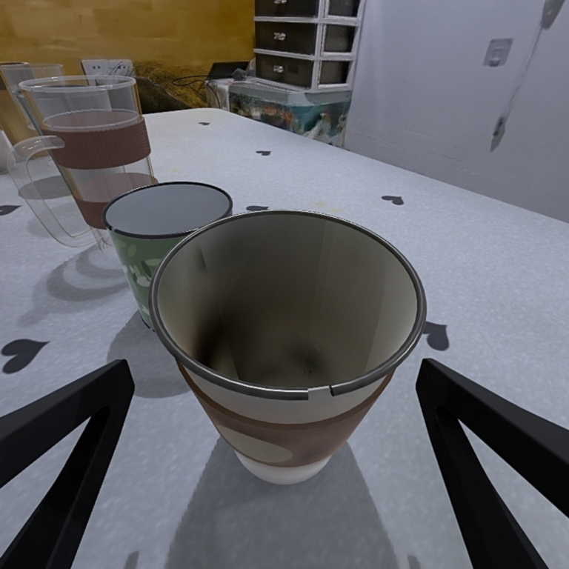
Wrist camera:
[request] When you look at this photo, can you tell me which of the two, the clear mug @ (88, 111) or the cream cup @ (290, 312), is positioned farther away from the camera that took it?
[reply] The clear mug.
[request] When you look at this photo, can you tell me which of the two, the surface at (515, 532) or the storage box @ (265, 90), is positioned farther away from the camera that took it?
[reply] The storage box @ (265, 90).
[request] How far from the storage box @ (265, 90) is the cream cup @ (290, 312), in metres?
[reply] 1.114 metres.
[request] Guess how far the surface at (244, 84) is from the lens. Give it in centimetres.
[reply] 114.3 centimetres.
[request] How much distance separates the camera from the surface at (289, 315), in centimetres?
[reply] 15.7 centimetres.
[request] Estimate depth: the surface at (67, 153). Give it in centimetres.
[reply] 21.1 centimetres.
